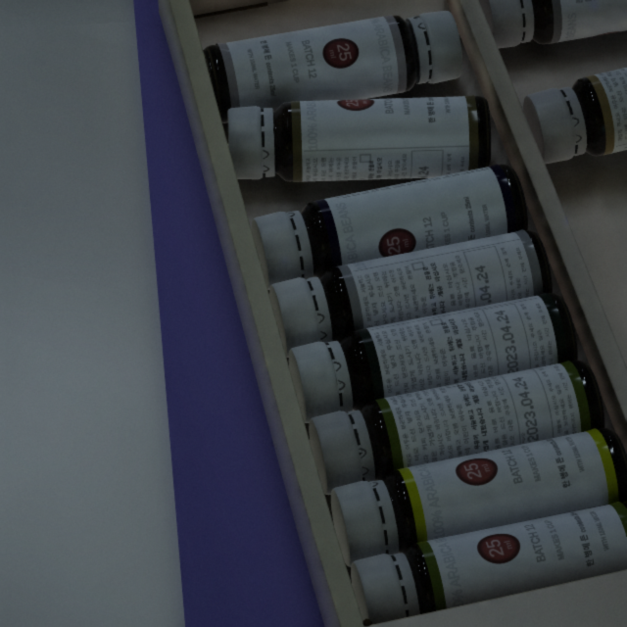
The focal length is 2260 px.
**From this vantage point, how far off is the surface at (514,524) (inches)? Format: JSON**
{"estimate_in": 23.2}

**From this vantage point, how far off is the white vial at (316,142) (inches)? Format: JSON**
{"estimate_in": 26.3}

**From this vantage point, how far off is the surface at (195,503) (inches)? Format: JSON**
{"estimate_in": 24.4}

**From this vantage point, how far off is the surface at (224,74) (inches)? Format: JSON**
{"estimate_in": 26.9}

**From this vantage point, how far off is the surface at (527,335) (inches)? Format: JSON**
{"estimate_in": 24.6}

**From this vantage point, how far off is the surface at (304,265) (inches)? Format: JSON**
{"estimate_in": 25.5}

